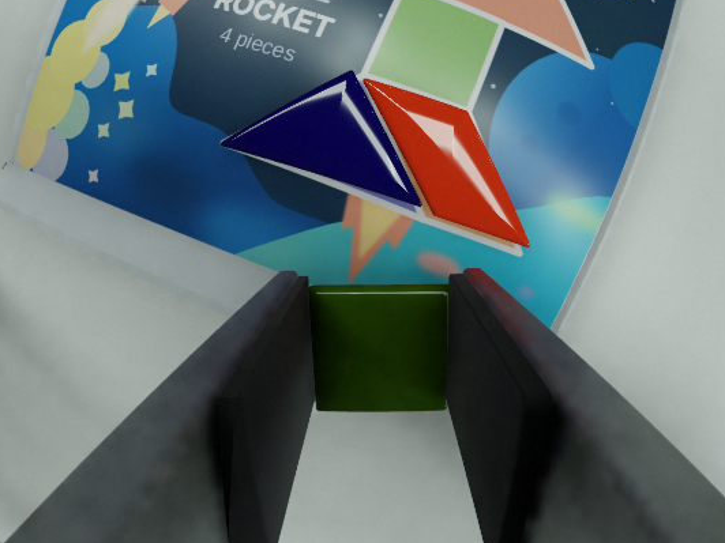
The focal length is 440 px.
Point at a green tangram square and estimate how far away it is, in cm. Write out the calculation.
Location: (393, 362)
Endpoints: (312, 348), (448, 348)
Span in pixels = 448 - 312 = 136 px
Real span ≈ 2.9 cm
Distance from the camera = focal length × real span / span in pixels = 440 × 2.9 / 136 = 9.4 cm
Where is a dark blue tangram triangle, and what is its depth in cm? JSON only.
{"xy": [337, 121], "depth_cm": 11.1}
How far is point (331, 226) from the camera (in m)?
0.120
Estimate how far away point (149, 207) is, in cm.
12.1
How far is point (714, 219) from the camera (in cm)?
14.0
